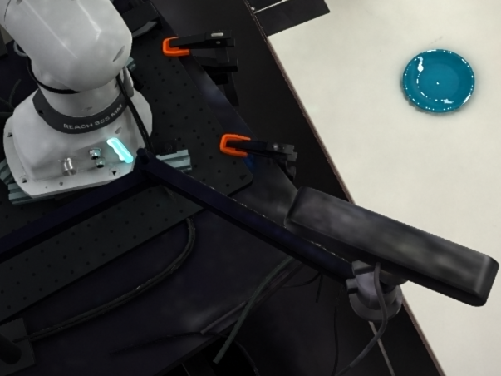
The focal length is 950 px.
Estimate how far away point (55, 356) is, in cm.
130.5
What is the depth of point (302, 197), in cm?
81.3
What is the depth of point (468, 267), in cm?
75.4
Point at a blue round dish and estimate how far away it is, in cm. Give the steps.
Position in the image: (439, 72)
Endpoints: (403, 75), (474, 86)
Span in the image = √((474 − 403)² + (86 − 75)²) = 72 px
Physical span ≈ 9.9 cm
Distance = focal length × physical span ÷ span in the image = 950 × 9.9 ÷ 72 = 130.6 cm
